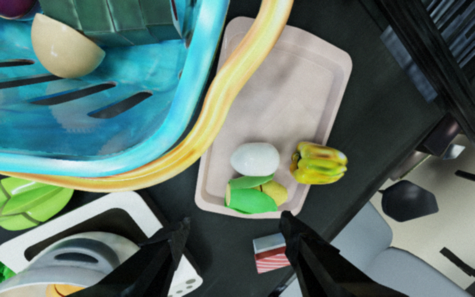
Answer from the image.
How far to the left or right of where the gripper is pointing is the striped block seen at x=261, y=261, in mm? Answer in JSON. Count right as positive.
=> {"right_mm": 35}
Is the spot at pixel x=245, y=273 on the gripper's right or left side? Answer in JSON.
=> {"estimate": "right"}
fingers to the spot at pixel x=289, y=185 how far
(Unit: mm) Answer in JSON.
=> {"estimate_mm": 138}
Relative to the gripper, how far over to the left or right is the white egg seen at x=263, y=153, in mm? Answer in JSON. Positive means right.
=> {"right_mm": 30}
